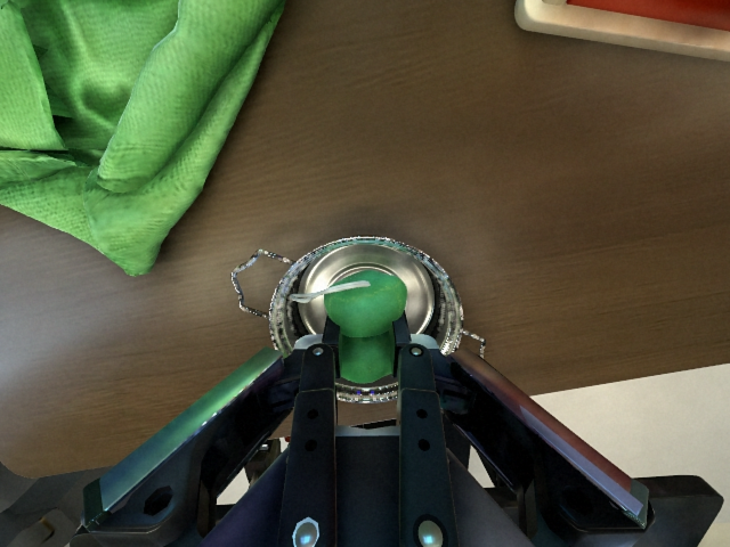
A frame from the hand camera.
how far away is the green doll near <359, 310> from the camera in this shot
A rough figure will do. Use a full sentence. Answer: The green doll near <359, 310> has a depth from the camera of 5 inches.
Is the spot at pixel <81, 129> farther from the camera than the spot at pixel <688, 6>, or is it the other way around? Use a full sentence. Answer: Of the spot at pixel <81, 129> and the spot at pixel <688, 6>, the one sitting further away is the spot at pixel <81, 129>.
Find the distance between the spot at pixel <367, 308> and the camera. A rough figure will do. Use a full sentence. Answer: The distance between the lens and the spot at pixel <367, 308> is 5 inches.
Work out whether the spot at pixel <386, 68> or the spot at pixel <309, 285> is the more distant one. Use a full sentence. Answer: Between the spot at pixel <309, 285> and the spot at pixel <386, 68>, the one that lies farther from the camera is the spot at pixel <309, 285>.
Is the spot at pixel <39, 39> nearer than 10 inches to the camera or not? (Y/N) Answer: Y
